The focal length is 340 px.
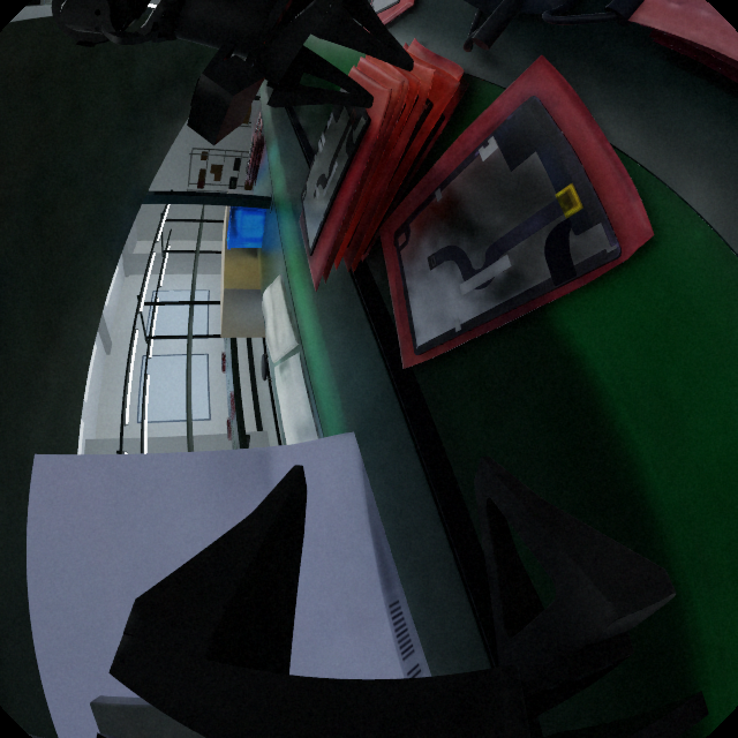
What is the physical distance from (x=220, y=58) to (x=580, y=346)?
27.5cm

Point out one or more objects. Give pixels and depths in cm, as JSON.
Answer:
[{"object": "stacked display panel", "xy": [349, 128], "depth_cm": 34.6}]

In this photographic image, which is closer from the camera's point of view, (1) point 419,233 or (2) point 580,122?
(2) point 580,122

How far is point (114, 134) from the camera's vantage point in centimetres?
48.1

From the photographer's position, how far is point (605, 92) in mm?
140

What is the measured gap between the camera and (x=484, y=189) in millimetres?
252

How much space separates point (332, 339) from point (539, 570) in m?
0.490

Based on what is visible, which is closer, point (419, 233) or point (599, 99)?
point (599, 99)

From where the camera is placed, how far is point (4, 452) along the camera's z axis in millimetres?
220

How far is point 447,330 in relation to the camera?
0.308m

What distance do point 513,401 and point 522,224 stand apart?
0.137 m

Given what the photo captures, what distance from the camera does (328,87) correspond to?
0.642 metres

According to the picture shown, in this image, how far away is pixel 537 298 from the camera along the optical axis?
0.220m

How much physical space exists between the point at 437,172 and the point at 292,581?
0.356 m

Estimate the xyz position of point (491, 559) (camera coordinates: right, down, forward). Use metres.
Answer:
(0.040, 0.062, 0.096)

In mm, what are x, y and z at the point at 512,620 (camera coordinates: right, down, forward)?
(44, 77, 80)

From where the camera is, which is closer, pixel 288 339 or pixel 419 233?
pixel 419 233

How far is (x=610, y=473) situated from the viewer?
0.575 feet
